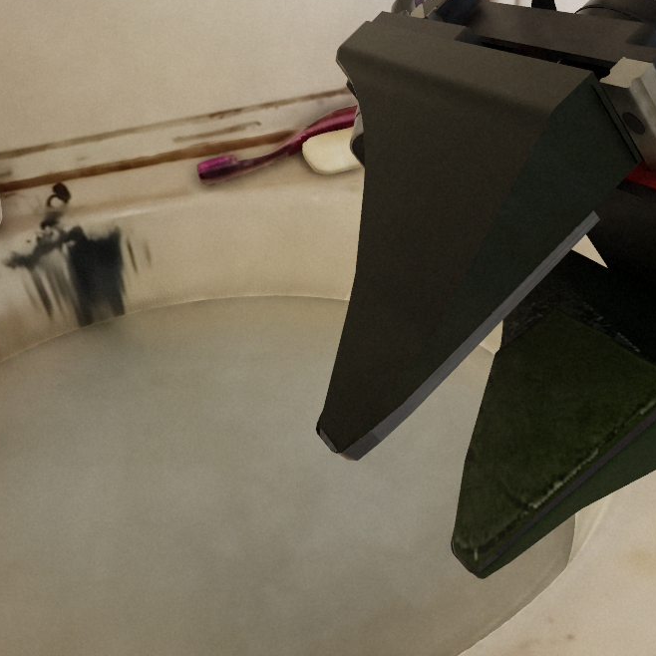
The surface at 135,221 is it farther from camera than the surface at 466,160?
yes
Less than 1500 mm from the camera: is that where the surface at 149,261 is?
yes
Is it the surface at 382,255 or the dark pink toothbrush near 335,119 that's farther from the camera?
the dark pink toothbrush near 335,119
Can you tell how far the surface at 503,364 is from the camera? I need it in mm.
251 mm
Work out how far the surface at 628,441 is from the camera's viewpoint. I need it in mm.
215 mm
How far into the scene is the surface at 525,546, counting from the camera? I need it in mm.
216 mm
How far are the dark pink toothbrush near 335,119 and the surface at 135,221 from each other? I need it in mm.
166 mm
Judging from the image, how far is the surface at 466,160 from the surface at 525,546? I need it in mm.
87 mm
